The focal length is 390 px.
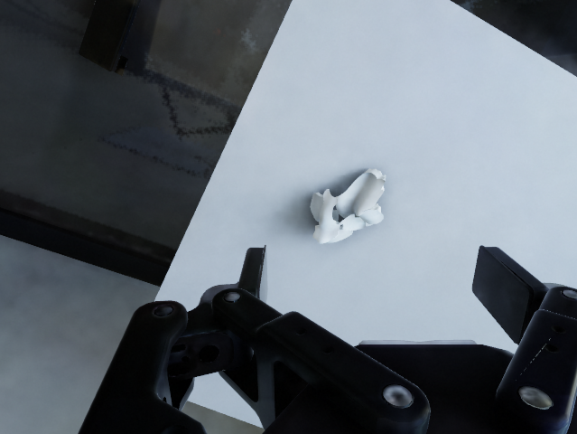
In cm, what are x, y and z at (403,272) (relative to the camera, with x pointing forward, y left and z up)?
(28.9, -8.7, -4.2)

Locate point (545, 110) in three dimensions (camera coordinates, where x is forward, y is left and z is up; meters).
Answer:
(0.250, -0.169, 0.069)

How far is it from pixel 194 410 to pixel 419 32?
0.611m

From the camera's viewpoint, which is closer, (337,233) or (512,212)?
(337,233)

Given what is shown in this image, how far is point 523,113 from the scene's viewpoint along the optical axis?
0.251 meters

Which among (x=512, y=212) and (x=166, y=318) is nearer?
(x=166, y=318)

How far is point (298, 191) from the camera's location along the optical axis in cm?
27.2

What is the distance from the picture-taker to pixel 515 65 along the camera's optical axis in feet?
0.795

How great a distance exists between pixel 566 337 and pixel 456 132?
0.196 m

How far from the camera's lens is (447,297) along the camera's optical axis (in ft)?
0.968

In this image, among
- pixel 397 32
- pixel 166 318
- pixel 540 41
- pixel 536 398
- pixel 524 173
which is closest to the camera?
pixel 536 398

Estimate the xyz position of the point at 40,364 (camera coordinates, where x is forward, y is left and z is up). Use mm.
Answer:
(593, 378, -225)

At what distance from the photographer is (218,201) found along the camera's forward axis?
0.904ft

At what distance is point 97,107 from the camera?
33.86 inches

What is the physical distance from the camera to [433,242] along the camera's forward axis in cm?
28.1

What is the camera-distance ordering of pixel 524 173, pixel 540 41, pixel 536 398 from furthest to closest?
pixel 540 41
pixel 524 173
pixel 536 398

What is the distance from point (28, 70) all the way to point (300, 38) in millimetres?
836

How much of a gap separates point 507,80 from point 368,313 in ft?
0.617

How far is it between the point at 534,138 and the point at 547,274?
106mm

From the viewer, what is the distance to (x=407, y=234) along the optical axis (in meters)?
0.280

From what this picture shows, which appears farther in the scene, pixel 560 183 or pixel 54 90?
pixel 54 90

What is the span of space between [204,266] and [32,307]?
1.878 ft

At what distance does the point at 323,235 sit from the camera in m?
0.250
